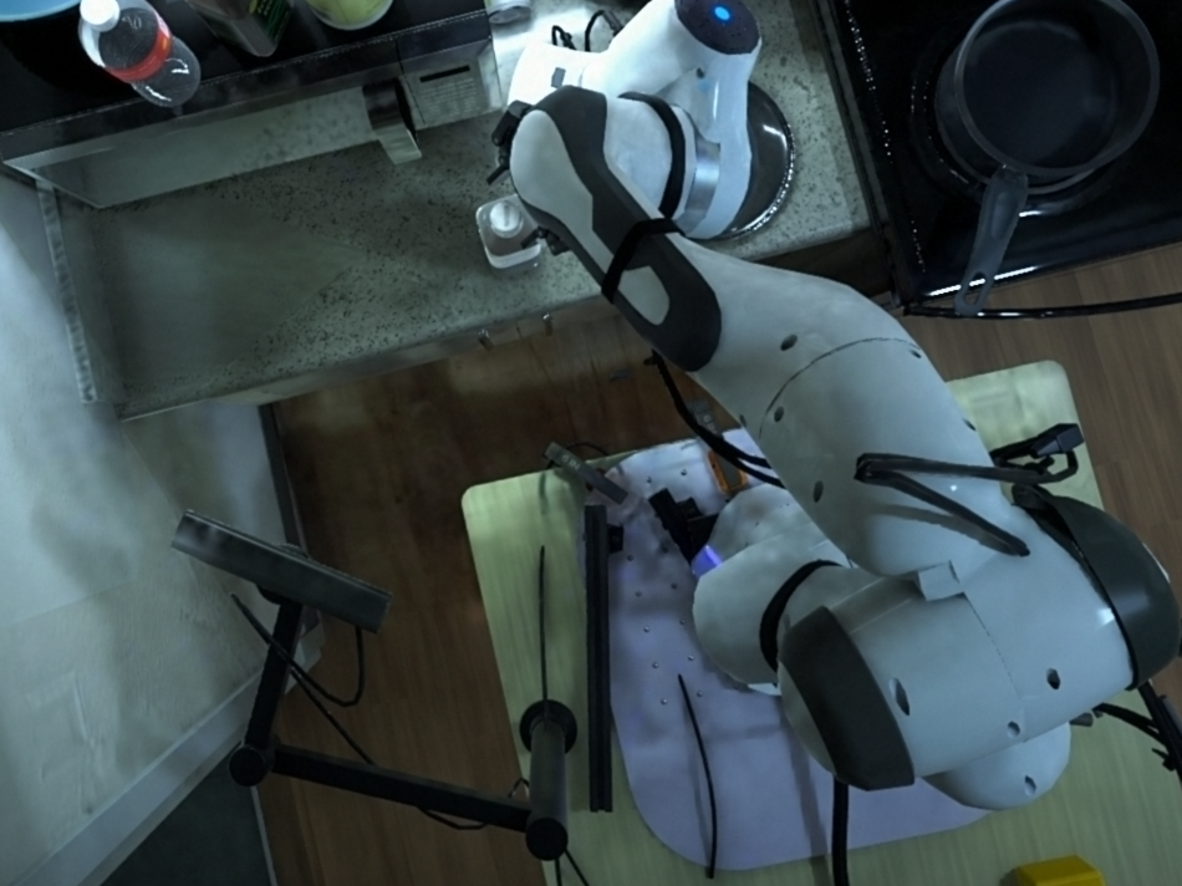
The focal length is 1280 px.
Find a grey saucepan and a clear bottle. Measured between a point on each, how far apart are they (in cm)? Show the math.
Grey saucepan: pixel (1032, 110), depth ≈ 132.6 cm
Clear bottle: pixel (167, 64), depth ≈ 109.3 cm
Offset across the image ≈ 85.0 cm
Depth offset = 132.6 - 109.3 = 23.3 cm
Distance = sqrt(offset across the image^2 + depth offset^2) = sqrt(85.0^2 + 23.3^2) = 88.1 cm
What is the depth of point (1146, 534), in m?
2.16
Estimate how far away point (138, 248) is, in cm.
147.7
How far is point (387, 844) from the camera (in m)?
2.24
